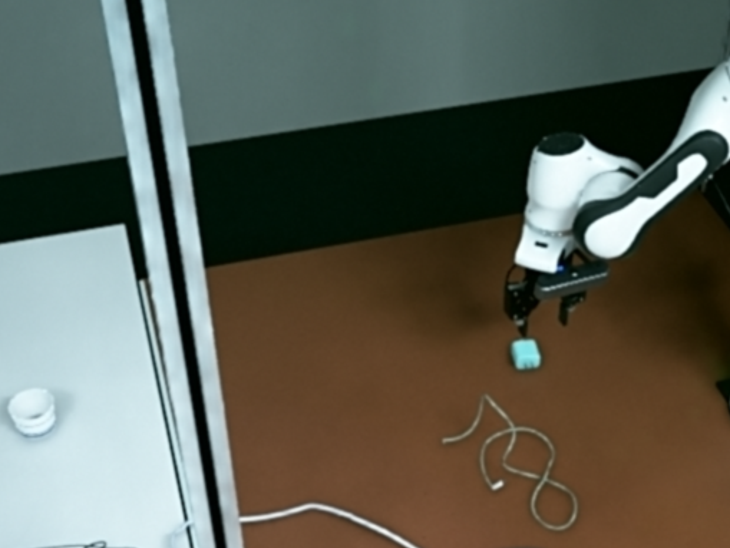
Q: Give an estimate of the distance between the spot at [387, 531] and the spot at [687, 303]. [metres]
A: 0.80 m
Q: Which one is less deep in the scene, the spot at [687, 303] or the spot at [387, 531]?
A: the spot at [387, 531]
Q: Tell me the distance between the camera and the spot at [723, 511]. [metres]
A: 1.96 m
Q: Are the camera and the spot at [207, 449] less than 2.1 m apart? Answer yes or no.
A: yes
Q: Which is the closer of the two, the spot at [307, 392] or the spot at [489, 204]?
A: the spot at [307, 392]
